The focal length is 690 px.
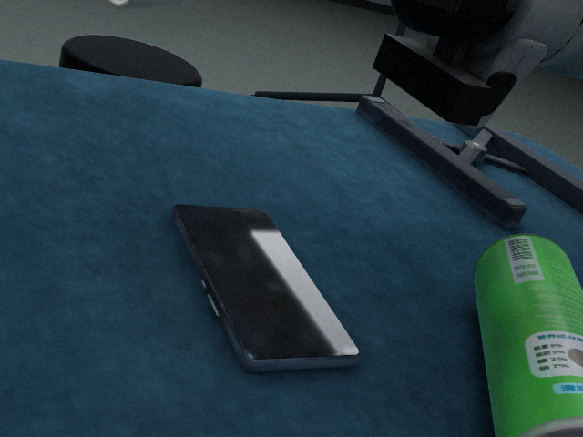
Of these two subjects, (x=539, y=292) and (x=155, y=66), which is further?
(x=155, y=66)

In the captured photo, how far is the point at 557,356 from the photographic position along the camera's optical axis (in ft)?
1.087

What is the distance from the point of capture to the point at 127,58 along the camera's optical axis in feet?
4.972

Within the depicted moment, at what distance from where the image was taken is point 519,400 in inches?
12.52

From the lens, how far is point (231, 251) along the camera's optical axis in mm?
434

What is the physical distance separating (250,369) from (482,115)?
0.744ft

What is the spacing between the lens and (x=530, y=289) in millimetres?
393

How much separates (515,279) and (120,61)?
1.242m

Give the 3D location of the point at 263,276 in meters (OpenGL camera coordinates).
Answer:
(-0.017, -0.035, -0.421)

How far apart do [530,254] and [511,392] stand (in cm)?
12.9

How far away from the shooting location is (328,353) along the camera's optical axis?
37.2cm

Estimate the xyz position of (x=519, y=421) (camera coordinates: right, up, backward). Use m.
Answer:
(0.101, -0.090, -0.307)

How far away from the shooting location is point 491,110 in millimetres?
449

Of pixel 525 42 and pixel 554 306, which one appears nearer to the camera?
pixel 554 306

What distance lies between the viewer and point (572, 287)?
0.404 meters

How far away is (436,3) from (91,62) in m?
1.200

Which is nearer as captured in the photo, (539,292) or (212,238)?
(539,292)

